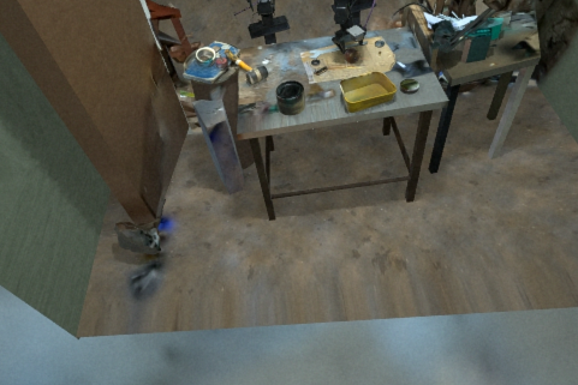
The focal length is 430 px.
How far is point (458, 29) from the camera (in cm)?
193.3
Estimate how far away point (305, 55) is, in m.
2.08
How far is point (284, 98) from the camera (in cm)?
179.1
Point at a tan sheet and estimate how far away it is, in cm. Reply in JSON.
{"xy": [365, 59], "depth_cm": 197.9}
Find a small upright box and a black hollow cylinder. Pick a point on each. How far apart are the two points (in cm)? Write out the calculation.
Small upright box: at (477, 48), depth ≈ 184.2 cm
Black hollow cylinder: at (286, 91), depth ≈ 185.9 cm
Difference across the image ≈ 83.7 cm
Depth difference = 185.9 - 184.2 = 1.7 cm
Straight-line distance = √(difference across the image² + depth difference²) = √(83.7² + 1.7²) = 83.7 cm
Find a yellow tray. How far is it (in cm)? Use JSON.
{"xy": [369, 92], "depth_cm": 183.3}
